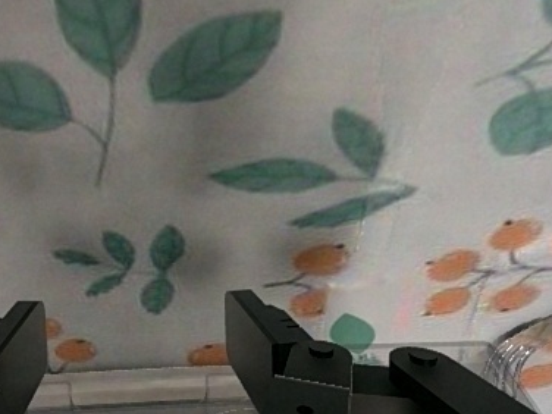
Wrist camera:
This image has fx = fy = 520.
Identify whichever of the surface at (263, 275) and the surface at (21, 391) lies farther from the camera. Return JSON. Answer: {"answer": "surface at (263, 275)"}
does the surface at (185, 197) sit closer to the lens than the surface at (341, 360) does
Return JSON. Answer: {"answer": false}
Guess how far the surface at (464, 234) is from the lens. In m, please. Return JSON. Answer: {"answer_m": 0.253}
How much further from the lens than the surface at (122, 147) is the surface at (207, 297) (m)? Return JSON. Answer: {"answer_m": 0.068}
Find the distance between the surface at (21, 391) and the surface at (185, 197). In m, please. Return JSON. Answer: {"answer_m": 0.098}
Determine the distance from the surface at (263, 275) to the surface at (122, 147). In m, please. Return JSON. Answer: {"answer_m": 0.095}
